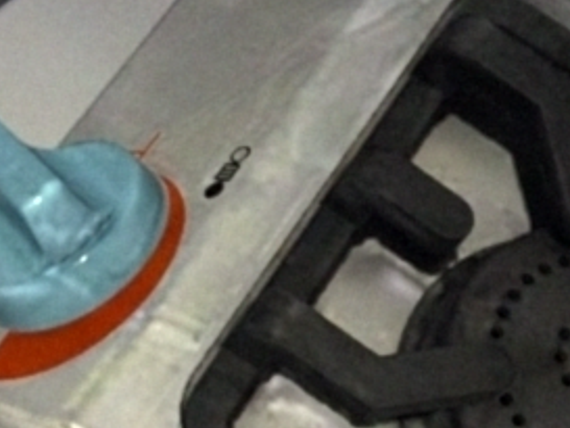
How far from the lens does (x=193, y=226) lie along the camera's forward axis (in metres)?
0.28

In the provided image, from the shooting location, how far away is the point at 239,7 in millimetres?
327

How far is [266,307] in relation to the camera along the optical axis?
0.26 meters

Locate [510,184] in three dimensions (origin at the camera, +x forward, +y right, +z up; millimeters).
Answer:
(331, 48, 6)

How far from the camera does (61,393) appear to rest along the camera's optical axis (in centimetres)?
26.4

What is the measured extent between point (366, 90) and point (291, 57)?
0.058 ft

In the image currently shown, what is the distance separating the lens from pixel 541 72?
0.29 m

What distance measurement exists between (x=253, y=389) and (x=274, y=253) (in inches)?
1.36

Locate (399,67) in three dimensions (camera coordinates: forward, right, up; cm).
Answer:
(30.1, 2.2, 2.8)

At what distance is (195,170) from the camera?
293 millimetres

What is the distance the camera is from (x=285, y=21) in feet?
1.03

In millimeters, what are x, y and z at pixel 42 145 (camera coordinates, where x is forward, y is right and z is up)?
(681, -107, 30)

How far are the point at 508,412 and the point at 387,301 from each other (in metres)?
0.04

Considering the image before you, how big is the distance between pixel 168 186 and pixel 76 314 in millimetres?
32

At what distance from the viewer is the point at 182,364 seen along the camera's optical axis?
267mm

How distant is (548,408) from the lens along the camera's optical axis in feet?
0.93
